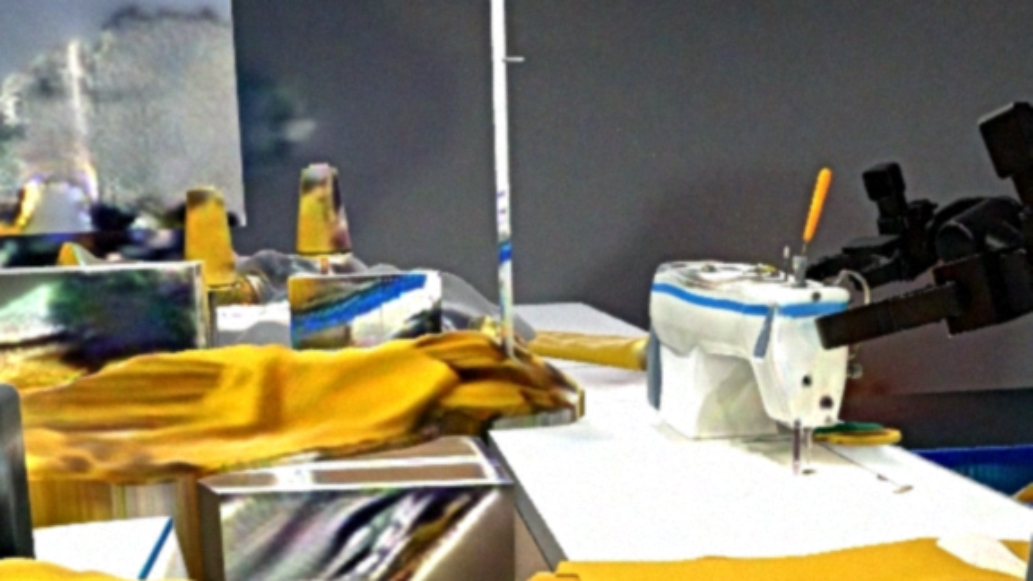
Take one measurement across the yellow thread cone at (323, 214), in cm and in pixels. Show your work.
Physical size ~ 16.9 cm
Edges: (323, 163), (323, 254)
Apparent size = 254 - 163 = 91 px
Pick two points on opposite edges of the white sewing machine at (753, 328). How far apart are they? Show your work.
Physical size ~ 23.7 cm
Edges: (731, 437), (766, 265)
Apparent size = sqrt((766 - 731)**2 + (437 - 265)**2) = 176 px
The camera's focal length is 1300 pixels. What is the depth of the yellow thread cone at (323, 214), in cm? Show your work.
Depth = focal length * physical size / apparent size = 1300 * 16.9 / 91 = 241.4 cm
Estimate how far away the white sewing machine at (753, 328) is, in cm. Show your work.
Depth = focal length * physical size / apparent size = 1300 * 23.7 / 176 = 175.1 cm
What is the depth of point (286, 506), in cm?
154.5
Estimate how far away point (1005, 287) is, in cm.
94.9
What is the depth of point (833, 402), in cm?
144.3
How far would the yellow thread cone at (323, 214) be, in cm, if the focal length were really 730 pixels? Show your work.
Depth = focal length * physical size / apparent size = 730 * 16.9 / 91 = 135.6 cm
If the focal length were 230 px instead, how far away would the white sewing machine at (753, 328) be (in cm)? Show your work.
Depth = focal length * physical size / apparent size = 230 * 23.7 / 176 = 31.0 cm
